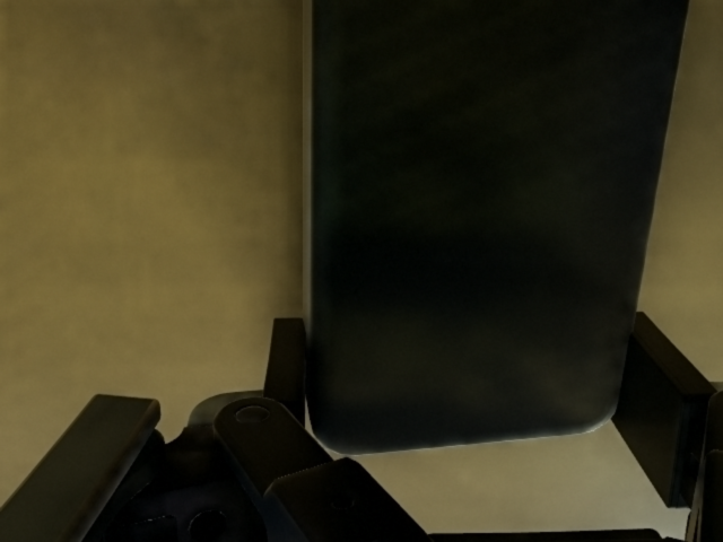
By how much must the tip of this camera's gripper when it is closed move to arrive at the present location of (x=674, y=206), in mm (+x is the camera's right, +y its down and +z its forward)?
(48, -31, 1)

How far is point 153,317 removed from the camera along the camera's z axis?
166 mm

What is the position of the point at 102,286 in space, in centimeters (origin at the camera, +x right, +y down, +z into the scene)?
(-5.2, 0.3, 16.1)

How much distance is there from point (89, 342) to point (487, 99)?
0.096m

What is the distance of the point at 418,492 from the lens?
0.199 metres

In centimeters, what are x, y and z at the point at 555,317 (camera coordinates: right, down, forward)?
(3.6, 0.9, 14.8)

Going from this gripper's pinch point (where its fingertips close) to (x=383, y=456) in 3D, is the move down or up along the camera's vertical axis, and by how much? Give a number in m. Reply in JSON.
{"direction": "down", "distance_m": 0.028}

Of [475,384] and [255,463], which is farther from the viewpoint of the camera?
[475,384]

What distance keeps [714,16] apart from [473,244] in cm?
6.9

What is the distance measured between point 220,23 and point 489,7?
49 millimetres

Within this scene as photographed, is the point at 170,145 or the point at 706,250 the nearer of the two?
the point at 170,145

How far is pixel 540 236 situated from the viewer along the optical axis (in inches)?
5.50

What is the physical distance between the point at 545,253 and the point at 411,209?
0.086 ft

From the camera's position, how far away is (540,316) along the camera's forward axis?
0.147 meters

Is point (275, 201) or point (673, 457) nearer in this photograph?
point (673, 457)

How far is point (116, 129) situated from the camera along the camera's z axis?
0.148m

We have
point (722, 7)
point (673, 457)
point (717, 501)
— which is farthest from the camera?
point (722, 7)

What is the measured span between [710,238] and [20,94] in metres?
0.145

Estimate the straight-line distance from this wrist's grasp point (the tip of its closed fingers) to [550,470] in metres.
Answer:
0.054

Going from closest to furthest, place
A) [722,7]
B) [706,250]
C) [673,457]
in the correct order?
1. [673,457]
2. [722,7]
3. [706,250]

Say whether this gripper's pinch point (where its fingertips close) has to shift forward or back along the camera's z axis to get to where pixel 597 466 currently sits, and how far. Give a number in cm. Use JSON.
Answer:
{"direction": "forward", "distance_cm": 3.2}

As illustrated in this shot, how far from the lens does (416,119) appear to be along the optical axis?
12.7 centimetres

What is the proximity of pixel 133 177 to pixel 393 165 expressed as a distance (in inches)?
2.11

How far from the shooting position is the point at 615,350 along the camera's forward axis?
153 mm

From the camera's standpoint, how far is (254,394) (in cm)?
13.6

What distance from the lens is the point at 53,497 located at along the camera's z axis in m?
0.095

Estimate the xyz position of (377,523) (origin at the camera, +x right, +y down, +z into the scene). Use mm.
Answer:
(2, 28, 89)
